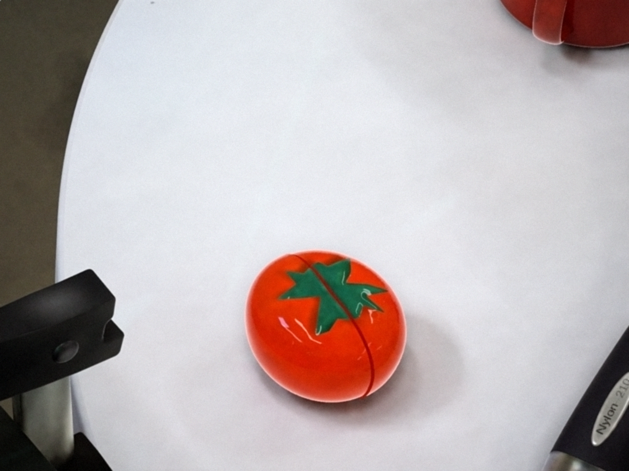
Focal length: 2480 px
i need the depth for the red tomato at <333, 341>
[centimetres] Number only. 89.6
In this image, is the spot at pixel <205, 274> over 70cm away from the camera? Yes.
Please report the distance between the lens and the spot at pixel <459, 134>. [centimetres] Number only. 104.3
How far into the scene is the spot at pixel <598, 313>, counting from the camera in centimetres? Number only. 97.5
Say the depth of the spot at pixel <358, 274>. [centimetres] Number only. 91.7
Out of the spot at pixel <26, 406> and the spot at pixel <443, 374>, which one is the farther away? spot at pixel <443, 374>
